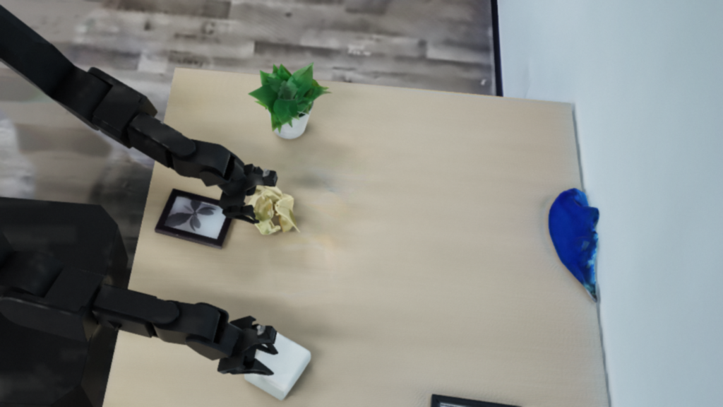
Please report the distance between the lens and the blue cloth seen at (580, 248). [feet] Reply in plain English.
=> Estimated at 6.1 ft.
Estimate how far from the lens the yellow cloth seen at (262, 196) is. [feet] Reply in plain English.
=> The yellow cloth seen at (262, 196) sits about 5.8 ft away.
Find how much deeper the green plant seen at (279, 92) is than pixel (48, 319) in this image. [feet] Reply in plain English.
=> 1.5 ft farther.
What's the distance to pixel (94, 266) from the camera position, in feet? Reply in plain English.
=> It's roughly 7.6 ft from the lens.
